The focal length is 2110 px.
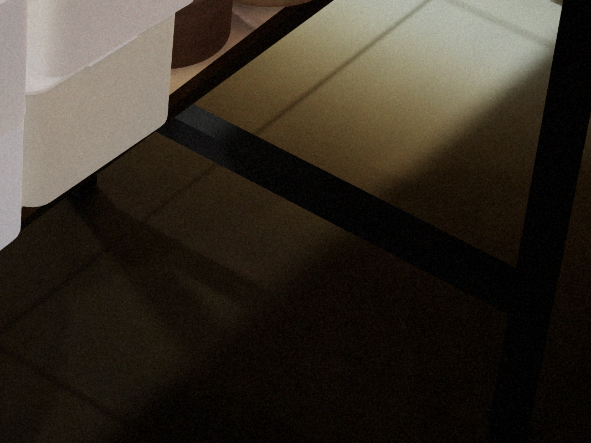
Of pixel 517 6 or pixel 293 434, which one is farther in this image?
pixel 517 6

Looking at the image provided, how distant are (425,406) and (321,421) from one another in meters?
0.104

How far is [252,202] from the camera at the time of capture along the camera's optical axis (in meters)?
2.250

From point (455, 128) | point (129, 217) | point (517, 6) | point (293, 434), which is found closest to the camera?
point (293, 434)

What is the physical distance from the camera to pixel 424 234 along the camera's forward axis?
1962mm

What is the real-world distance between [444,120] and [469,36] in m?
0.172

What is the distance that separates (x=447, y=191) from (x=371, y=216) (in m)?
0.322

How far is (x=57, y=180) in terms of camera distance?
1073 mm

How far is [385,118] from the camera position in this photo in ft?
7.797

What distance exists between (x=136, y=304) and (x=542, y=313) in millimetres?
434

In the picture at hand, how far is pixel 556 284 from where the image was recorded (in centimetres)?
191.1

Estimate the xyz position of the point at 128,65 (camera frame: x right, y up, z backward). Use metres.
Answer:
(-0.085, 0.080, -1.077)

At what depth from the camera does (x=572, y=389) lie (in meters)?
2.064

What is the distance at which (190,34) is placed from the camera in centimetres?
116.4

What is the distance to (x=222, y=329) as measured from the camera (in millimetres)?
2096

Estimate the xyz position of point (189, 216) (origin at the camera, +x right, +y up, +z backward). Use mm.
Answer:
(-112, 5, -2225)

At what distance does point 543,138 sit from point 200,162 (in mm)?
593

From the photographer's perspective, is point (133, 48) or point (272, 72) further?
point (272, 72)

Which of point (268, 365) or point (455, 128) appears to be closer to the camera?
point (268, 365)

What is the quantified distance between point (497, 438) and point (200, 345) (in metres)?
0.305

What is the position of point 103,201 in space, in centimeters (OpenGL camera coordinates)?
(-20.3, 2.1, -223.5)

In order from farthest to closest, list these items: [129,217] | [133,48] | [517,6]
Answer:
[517,6] → [129,217] → [133,48]

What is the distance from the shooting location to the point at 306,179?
2.013m
